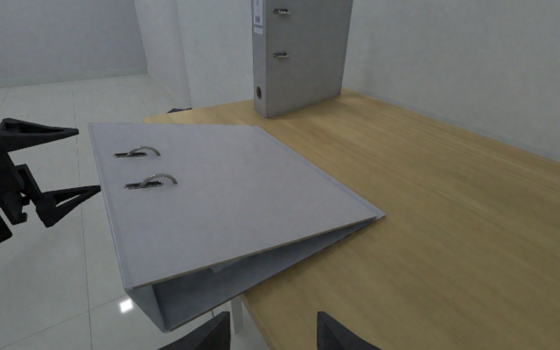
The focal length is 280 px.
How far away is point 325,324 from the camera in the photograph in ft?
0.295

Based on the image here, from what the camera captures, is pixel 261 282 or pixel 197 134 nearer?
pixel 261 282

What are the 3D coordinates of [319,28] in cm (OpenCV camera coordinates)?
(9.2, -34.0, 65.0)

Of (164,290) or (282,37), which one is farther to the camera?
(282,37)

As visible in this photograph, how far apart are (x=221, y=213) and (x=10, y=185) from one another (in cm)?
26.6

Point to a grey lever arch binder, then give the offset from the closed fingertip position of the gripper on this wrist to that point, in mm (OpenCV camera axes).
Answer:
(235,193), offset (-50, -37, 221)

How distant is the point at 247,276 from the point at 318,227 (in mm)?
90

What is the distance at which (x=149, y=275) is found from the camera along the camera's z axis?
0.666ft

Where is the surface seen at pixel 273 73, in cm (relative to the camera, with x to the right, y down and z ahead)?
(-1.4, -21.8, 60.6)

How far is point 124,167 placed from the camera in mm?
331

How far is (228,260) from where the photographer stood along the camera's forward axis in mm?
233

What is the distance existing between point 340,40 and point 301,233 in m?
0.616

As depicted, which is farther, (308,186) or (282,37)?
(282,37)

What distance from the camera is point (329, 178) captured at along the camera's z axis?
43.6 centimetres

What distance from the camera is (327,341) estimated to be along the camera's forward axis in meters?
0.086

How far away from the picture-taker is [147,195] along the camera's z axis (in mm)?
290

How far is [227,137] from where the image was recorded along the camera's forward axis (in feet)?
1.628

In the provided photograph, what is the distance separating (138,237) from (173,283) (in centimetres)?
6.6
